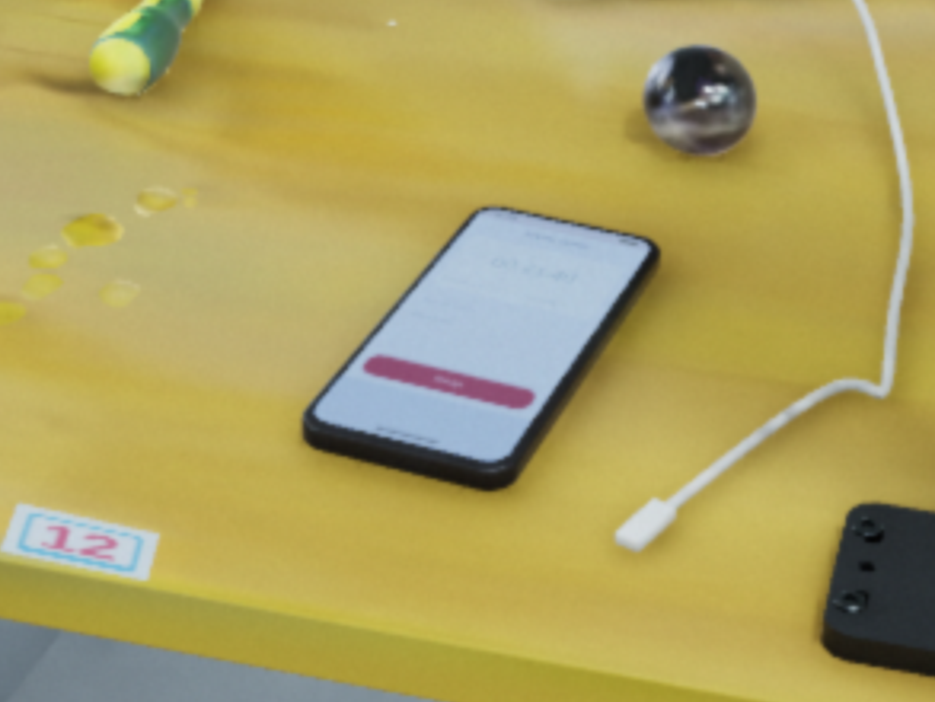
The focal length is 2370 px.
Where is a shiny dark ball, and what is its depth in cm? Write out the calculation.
Location: (710, 106)
Edge pixels: (642, 100), (756, 100)
Size in pixels = 756 − 642 = 114 px
Physical size ≈ 4.8 cm
Depth = focal length × physical size ÷ size in pixels = 2370 × 4.8 ÷ 114 = 99.8 cm
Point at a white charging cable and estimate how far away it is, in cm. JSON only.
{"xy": [639, 524], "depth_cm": 76.4}
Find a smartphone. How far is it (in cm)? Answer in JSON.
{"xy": [413, 397], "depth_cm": 81.5}
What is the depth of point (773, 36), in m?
1.11
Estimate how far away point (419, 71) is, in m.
1.06
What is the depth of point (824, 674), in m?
0.71
